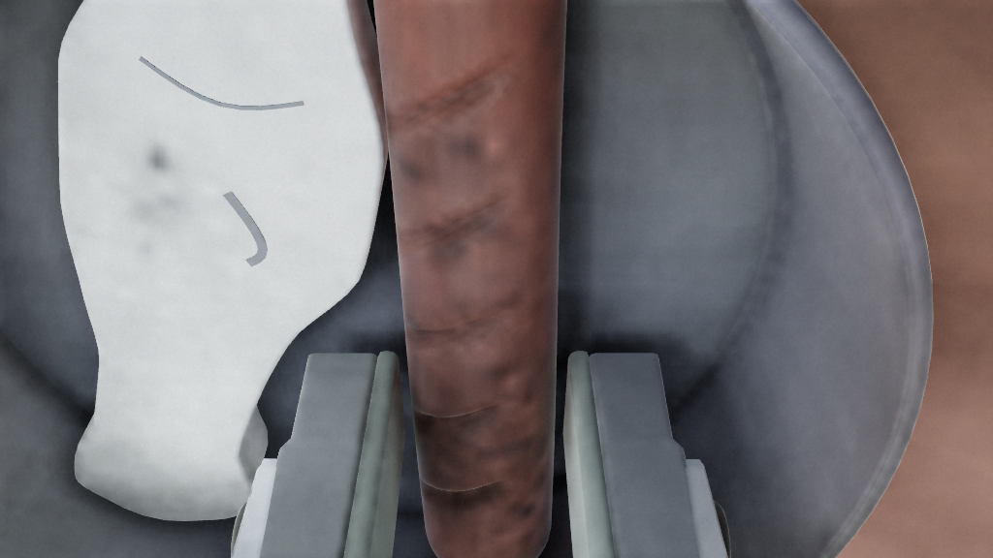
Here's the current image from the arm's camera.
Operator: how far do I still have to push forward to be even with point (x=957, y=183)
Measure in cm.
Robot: Around 1.4 cm.
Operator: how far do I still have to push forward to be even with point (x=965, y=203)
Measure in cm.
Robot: Around 1.4 cm.
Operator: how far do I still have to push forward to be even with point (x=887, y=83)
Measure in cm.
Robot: Around 1.4 cm.
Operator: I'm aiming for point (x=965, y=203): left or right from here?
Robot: Right.
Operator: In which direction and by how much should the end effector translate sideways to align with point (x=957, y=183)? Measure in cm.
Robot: 6.5 cm to the right.
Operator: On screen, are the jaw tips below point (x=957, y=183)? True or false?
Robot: True.
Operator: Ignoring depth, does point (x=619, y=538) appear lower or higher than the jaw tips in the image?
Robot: Lower.
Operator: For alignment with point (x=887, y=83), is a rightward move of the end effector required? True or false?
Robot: True.
